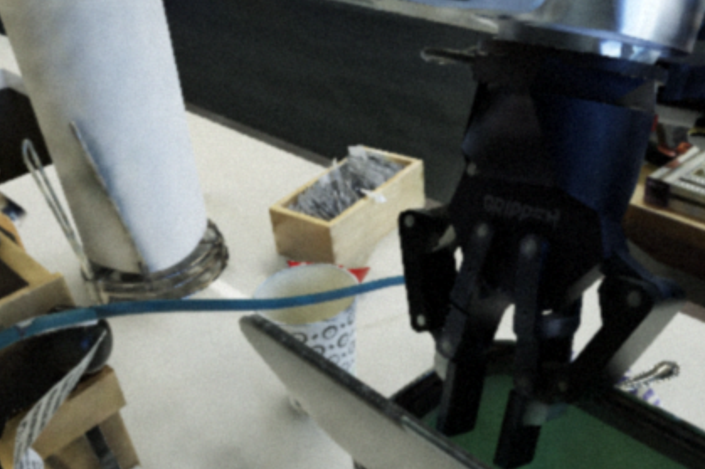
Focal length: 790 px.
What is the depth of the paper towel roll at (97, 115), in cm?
75.2
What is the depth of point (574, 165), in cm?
29.1
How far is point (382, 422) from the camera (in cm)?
23.2
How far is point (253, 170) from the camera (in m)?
1.084
